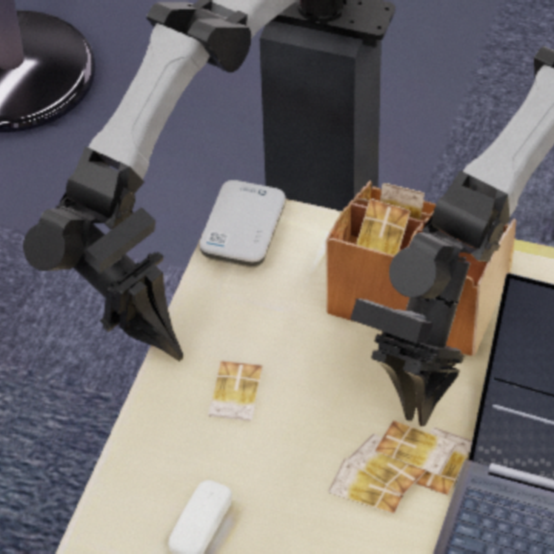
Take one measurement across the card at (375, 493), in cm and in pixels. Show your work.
Physical size ≈ 8.7 cm
Opposite edges: (335, 474), (399, 504)
Size in pixels = √((399 - 335)² + (504 - 474)²) = 71 px
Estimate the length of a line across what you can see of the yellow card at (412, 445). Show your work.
Physical size ≈ 8.6 cm
Opposite edges: (383, 435), (449, 459)
Size in pixels = √((449 - 383)² + (459 - 435)²) = 70 px
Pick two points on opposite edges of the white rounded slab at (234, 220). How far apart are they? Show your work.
Physical size ≈ 8.8 cm
Opposite edges: (212, 212), (273, 235)
Size in pixels = √((273 - 212)² + (235 - 212)²) = 65 px
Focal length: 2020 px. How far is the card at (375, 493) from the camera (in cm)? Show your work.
Depth = focal length · physical size / size in pixels = 2020 · 8.7 / 71 = 247.5 cm
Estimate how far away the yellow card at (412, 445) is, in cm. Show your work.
Depth = focal length · physical size / size in pixels = 2020 · 8.6 / 70 = 248.2 cm
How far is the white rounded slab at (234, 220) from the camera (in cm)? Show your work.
Depth = focal length · physical size / size in pixels = 2020 · 8.8 / 65 = 273.5 cm
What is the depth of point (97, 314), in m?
3.505
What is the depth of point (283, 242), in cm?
262.5
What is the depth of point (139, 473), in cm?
239.3
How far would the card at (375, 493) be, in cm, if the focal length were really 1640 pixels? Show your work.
Depth = focal length · physical size / size in pixels = 1640 · 8.7 / 71 = 201.0 cm
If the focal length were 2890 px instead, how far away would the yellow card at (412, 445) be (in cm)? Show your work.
Depth = focal length · physical size / size in pixels = 2890 · 8.6 / 70 = 355.1 cm
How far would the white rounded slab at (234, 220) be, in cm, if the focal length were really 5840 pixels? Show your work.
Depth = focal length · physical size / size in pixels = 5840 · 8.8 / 65 = 790.6 cm
